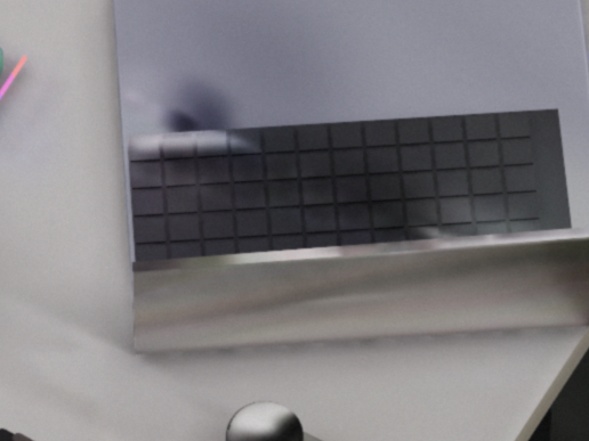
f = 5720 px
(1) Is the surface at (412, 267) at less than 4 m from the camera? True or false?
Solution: true
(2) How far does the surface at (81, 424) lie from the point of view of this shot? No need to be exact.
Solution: ~3.0 m
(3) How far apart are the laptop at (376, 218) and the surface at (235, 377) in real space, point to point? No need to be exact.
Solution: ~0.1 m
